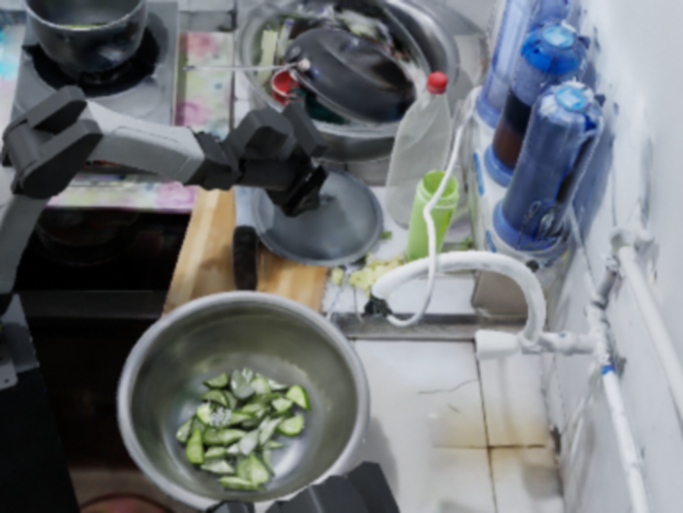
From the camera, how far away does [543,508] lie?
1.51 meters

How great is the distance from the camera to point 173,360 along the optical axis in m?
1.47

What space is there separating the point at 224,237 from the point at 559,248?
53.3cm

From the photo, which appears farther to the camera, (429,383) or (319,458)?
(429,383)

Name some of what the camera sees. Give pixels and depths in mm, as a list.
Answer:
- curved white pipe [502, 264]: 1180 mm
- clear plastic bottle [431, 129]: 1554 mm
- steel bowl [333, 380]: 1468 mm
- water filter [543, 150]: 1347 mm

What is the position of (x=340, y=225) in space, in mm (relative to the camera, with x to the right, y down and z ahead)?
(-2, -51, 1667)

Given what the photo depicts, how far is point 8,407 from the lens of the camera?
5.108 feet

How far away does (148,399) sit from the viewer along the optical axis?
4.671 ft

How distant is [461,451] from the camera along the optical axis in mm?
1559

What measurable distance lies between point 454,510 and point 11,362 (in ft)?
2.26

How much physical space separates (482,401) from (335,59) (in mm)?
637

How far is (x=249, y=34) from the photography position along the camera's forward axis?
70.78 inches

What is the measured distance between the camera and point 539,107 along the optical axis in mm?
1335

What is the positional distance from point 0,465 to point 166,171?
65.2 cm

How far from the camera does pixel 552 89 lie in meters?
1.34

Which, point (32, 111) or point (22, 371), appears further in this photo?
point (22, 371)

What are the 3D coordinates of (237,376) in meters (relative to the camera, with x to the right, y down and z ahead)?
(-0.153, 0.177, 1.491)

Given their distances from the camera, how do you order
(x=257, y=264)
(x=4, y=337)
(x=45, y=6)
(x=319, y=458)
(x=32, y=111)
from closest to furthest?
(x=32, y=111)
(x=319, y=458)
(x=4, y=337)
(x=257, y=264)
(x=45, y=6)
